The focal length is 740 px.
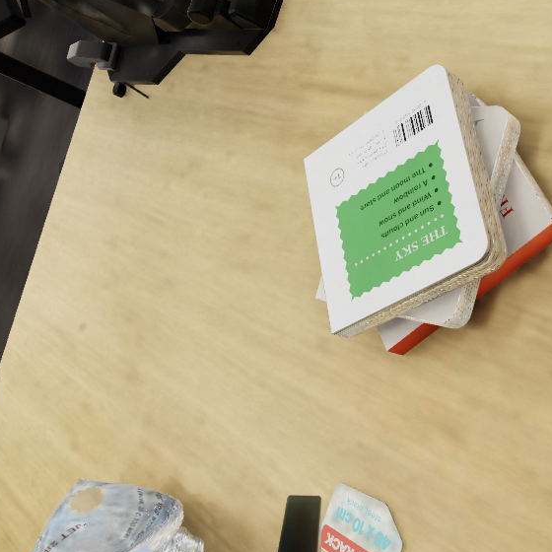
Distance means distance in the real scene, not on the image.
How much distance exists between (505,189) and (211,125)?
0.852 ft

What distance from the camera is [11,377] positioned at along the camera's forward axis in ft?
2.216

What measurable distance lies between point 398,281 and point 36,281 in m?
0.444

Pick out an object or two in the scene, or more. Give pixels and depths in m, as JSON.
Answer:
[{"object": "white board book", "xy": [405, 172], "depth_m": 0.339}]

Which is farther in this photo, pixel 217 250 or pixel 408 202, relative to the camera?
pixel 217 250

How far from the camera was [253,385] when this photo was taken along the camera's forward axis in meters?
0.439

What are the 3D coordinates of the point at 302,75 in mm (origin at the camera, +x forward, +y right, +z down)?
(475, 17, -123)

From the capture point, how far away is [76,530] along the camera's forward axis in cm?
43.3

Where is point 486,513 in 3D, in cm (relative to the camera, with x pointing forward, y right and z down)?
(31.0, 9.2, 10.4)

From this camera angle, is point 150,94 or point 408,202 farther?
point 150,94

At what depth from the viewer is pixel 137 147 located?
0.602 meters

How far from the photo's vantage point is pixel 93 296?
601mm

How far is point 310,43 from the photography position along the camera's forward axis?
0.476 m

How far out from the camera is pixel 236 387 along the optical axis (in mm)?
450

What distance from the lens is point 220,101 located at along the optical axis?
533 millimetres

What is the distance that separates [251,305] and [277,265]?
1.18 inches

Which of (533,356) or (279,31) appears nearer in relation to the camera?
(533,356)

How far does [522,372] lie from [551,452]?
3.8 cm
